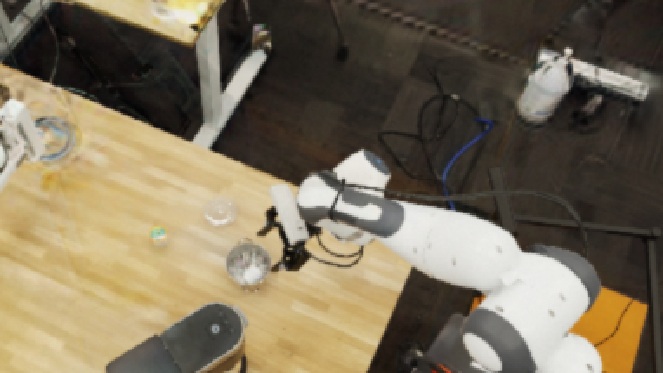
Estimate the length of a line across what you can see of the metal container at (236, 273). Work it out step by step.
True size ~ 12.6 cm
Edges: (231, 248), (265, 281)
Apparent size = sqrt((265 - 231)**2 + (281 - 248)**2) = 47 px
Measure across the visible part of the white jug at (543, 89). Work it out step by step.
True size ~ 32.1 cm
Edges: (527, 112), (572, 50)
Apparent size = sqrt((572 - 527)**2 + (112 - 50)**2) = 77 px
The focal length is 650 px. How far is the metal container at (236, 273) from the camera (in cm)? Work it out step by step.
Depth = focal length * true size / apparent size = 650 * 12.6 / 47 = 174.3 cm
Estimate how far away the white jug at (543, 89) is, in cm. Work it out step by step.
Depth = focal length * true size / apparent size = 650 * 32.1 / 77 = 271.0 cm
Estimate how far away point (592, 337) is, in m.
2.424
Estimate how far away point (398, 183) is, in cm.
270.5
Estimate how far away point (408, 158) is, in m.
2.754
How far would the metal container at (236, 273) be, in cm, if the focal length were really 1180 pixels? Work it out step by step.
Depth = focal length * true size / apparent size = 1180 * 12.6 / 47 = 316.3 cm
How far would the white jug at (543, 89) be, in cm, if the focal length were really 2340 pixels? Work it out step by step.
Depth = focal length * true size / apparent size = 2340 * 32.1 / 77 = 975.5 cm
